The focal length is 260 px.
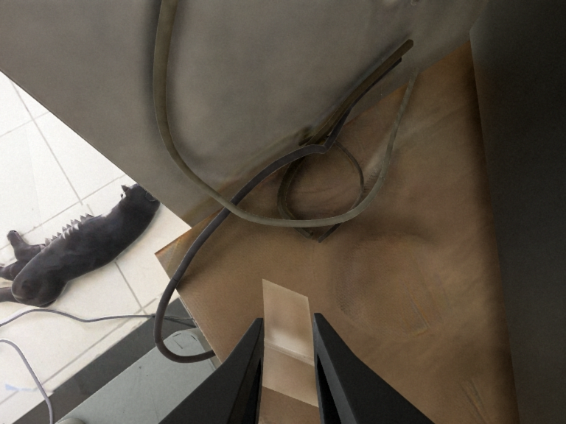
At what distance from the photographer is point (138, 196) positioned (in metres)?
0.853

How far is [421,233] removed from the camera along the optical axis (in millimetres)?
156

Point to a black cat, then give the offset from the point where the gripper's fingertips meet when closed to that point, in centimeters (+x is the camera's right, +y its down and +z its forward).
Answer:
(97, 234), offset (-58.3, 2.2, 70.7)

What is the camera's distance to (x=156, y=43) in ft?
0.248

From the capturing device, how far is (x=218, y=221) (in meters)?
0.145

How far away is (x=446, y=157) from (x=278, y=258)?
13.2 cm

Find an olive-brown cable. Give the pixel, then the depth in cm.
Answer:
[342, 110], 17.1 cm

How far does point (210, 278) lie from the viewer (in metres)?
0.148

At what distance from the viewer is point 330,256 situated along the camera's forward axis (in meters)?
0.152

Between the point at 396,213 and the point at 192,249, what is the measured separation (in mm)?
123

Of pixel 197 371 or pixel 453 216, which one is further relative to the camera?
pixel 197 371

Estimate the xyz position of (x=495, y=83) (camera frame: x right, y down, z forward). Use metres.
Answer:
(0.130, -0.078, 0.158)

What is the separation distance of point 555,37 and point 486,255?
4.39 inches

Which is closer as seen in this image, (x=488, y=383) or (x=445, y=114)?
(x=488, y=383)

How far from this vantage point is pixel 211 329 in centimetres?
13.9

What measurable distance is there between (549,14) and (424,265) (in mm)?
138

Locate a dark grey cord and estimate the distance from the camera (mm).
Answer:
[164,304], 145 mm

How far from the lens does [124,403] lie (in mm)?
565

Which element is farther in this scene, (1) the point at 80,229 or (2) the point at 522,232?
(1) the point at 80,229

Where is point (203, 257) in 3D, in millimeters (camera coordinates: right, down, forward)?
(-47, 27, 153)
